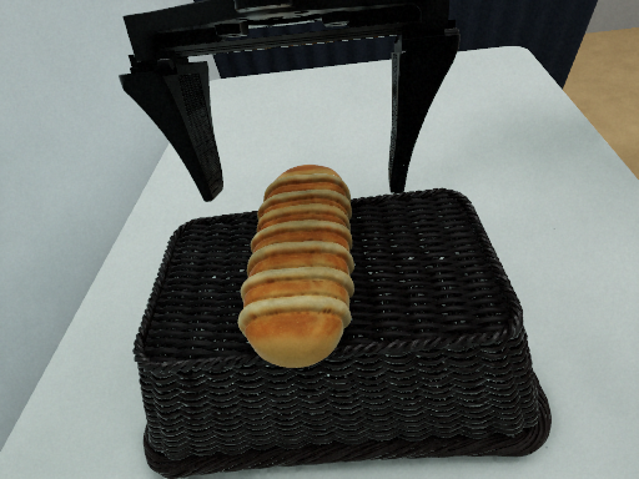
Operator: Guess how far point (185, 75) is from the lens. In centimeters, please.
Robot: 17.4 cm or so.
Operator: Guess how far the black basket seen at (240, 442) is from the lens. In centimeters, please.
Robot: 23.3 cm or so.
Operator: Guess how far point (271, 367) is from the lens. In centimeters, please.
Robot: 20.3 cm or so.
